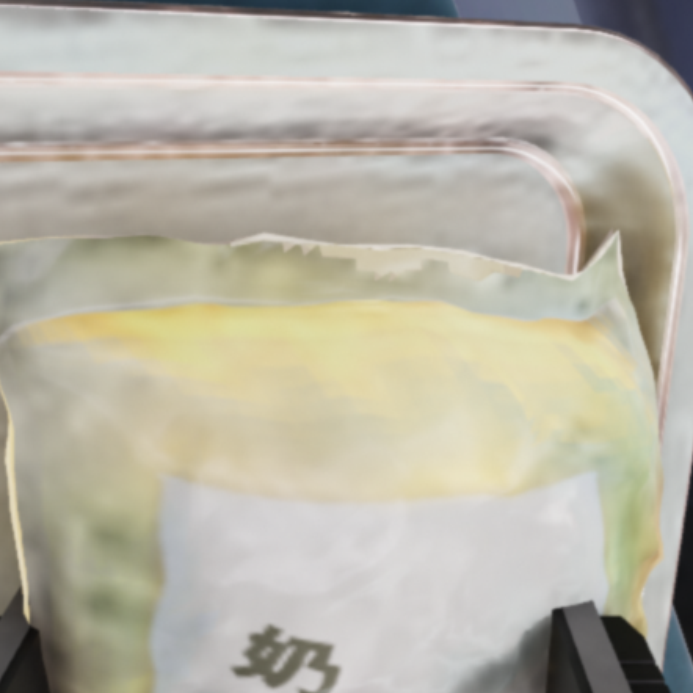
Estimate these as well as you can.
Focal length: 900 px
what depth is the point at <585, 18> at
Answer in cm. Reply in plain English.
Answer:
Measured from the camera, the point at <585, 18> is 34.5 cm away.
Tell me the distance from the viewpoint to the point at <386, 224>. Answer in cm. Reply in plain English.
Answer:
The point at <386, 224> lies at roughly 16.1 cm from the camera.
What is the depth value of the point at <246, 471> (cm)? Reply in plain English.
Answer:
The point at <246, 471> is at a depth of 11.5 cm.
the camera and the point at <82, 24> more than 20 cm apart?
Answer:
no
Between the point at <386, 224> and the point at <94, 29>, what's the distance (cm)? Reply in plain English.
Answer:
Between the point at <386, 224> and the point at <94, 29>, the distance is 6.3 cm.
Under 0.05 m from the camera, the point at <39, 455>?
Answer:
no
